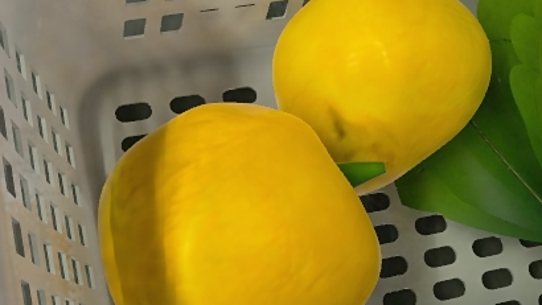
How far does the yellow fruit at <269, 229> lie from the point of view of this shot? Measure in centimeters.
~17.4 centimeters
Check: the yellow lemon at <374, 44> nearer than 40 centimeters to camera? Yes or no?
yes
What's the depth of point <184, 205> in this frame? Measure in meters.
~0.176 meters
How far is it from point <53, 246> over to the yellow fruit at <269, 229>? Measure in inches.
~1.7 inches
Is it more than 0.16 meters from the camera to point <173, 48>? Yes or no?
yes
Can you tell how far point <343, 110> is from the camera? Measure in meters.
~0.209 meters
